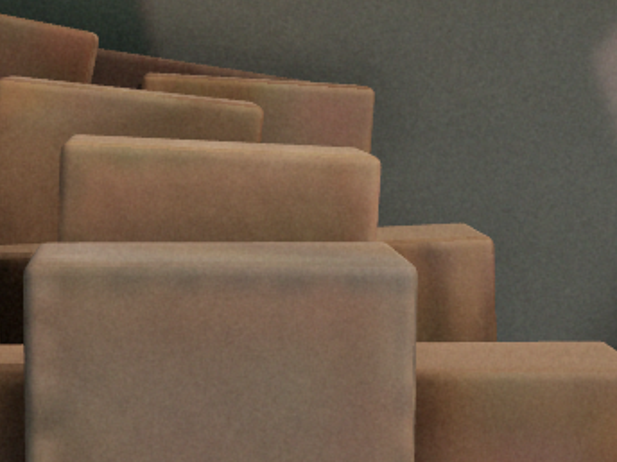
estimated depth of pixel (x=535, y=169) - 24.7 cm
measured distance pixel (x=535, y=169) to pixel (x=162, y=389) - 12.8 cm
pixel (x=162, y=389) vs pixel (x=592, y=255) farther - pixel (x=592, y=255)
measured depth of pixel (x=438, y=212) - 24.6 cm
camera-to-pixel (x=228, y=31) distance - 24.2 cm
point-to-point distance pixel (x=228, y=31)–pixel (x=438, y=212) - 3.4 cm
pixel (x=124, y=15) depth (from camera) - 24.1 cm
